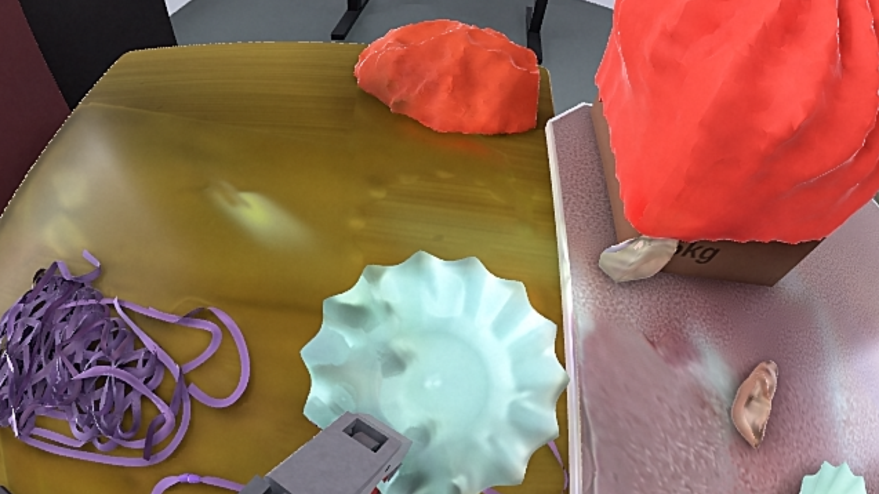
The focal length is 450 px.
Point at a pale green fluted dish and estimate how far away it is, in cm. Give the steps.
Position in the image: (440, 382)
Opposite edges: (354, 285), (525, 468)
Size in the image = √((525 − 354)² + (468 − 285)²) = 250 px
Physical size ≈ 18.1 cm
Depth = focal length × physical size ÷ size in the image = 450 × 18.1 ÷ 250 = 32.6 cm
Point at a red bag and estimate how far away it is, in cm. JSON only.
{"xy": [458, 60], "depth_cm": 59.0}
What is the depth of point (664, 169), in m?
0.369
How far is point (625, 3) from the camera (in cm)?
33.8
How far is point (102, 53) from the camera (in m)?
1.003
